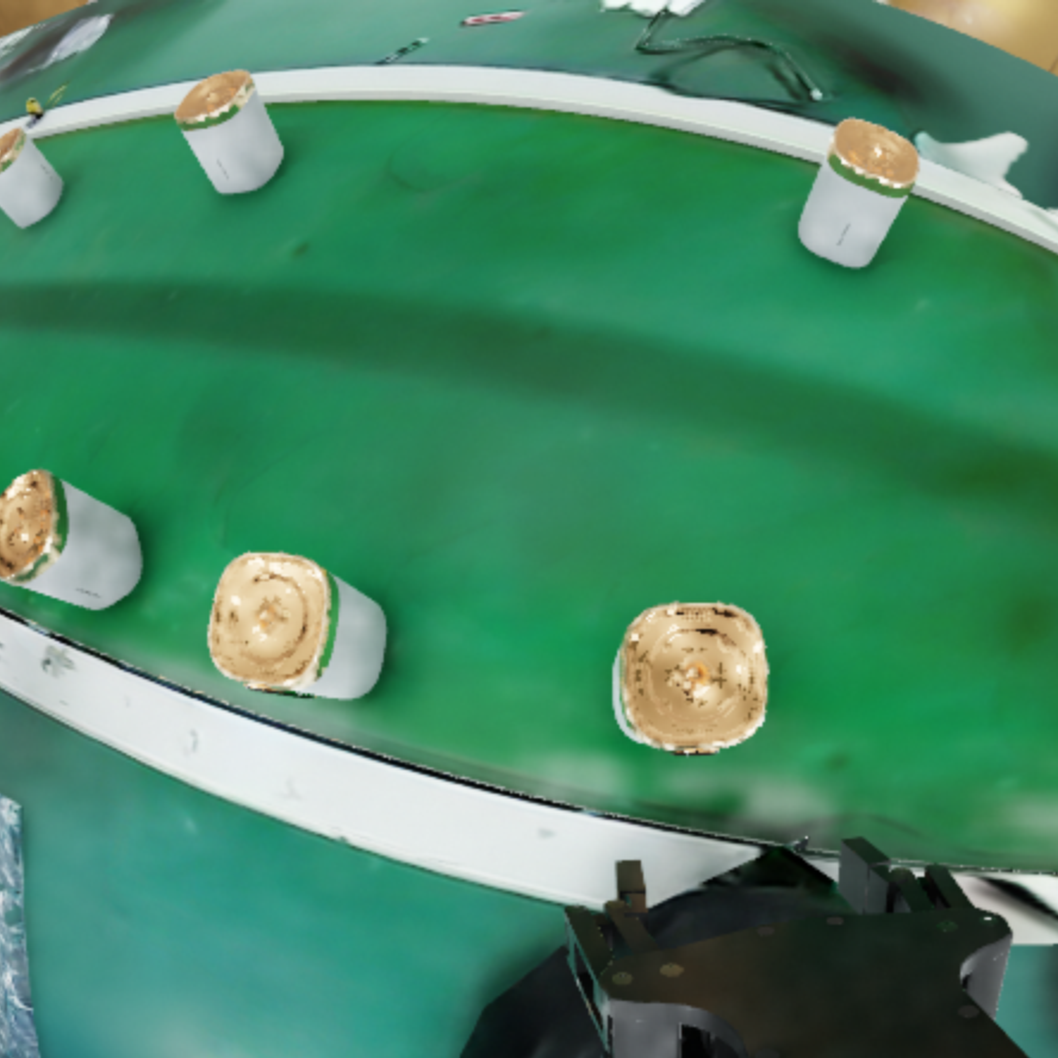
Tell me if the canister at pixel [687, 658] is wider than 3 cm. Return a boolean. True
